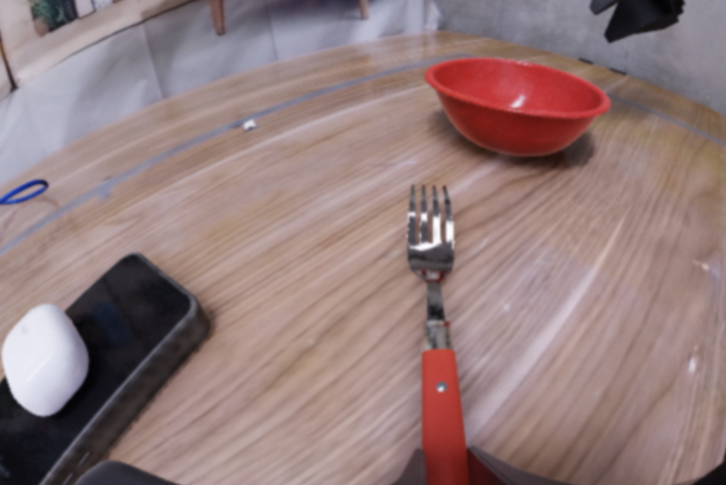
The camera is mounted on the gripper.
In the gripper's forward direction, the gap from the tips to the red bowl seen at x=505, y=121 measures six inches.
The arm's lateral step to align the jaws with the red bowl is two inches to the right.
